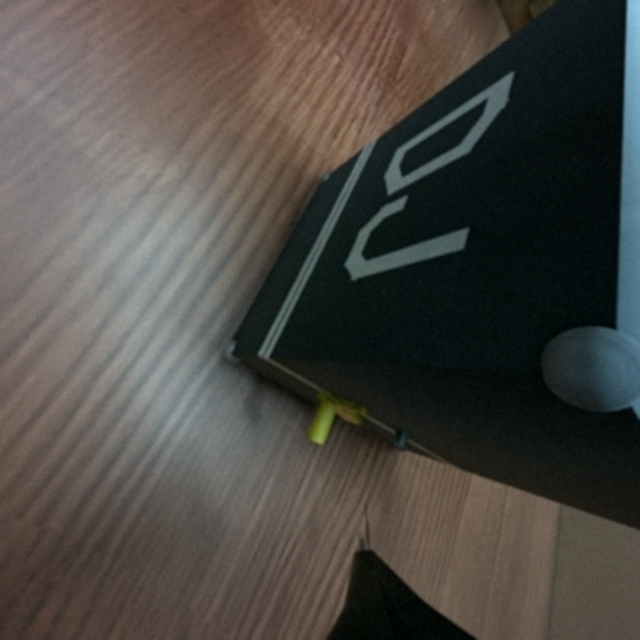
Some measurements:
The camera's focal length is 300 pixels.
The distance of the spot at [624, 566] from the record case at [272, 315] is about 54.5 cm.
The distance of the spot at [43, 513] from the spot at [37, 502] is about 0.5 cm.
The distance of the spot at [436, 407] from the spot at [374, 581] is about 4.4 cm.
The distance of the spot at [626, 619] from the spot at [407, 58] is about 65.7 cm.
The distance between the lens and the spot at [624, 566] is 36.5 cm.
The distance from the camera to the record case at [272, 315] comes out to 14.1 cm.
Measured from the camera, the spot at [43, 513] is 11.9 cm away.
